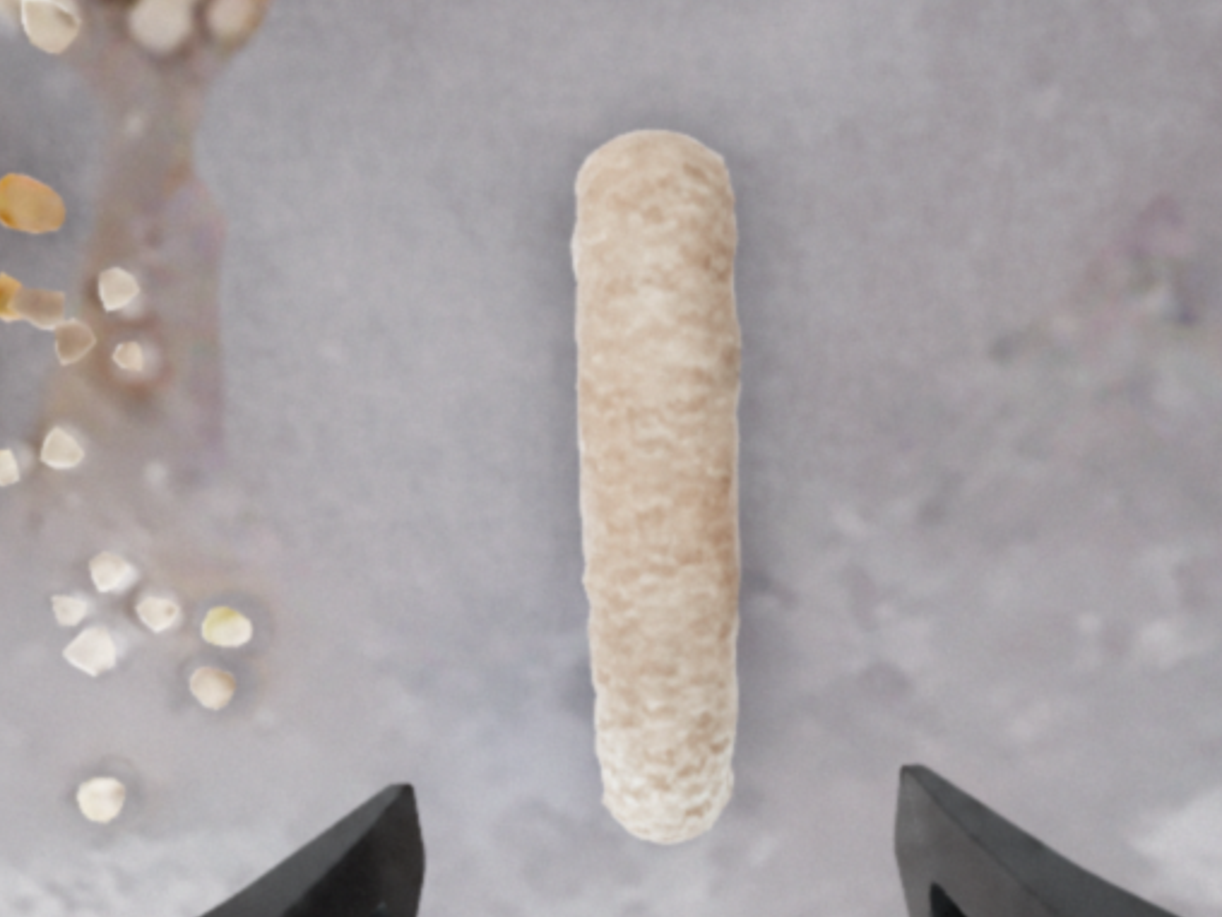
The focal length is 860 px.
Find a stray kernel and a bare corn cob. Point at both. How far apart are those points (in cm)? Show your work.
Stray kernel: pixel (15, 208), depth ≈ 13.6 cm
Bare corn cob: pixel (655, 251), depth ≈ 12.1 cm
Difference in the image plane ≈ 10.2 cm
Depth difference = 13.6 − 12.1 = 1.5 cm
Total distance = √(difference in the image plane² + depth difference²) = √(10.2² + 1.5²) = 10.3 cm
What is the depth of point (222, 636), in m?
0.153
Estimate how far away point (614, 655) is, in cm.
13.4
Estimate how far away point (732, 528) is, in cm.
13.5
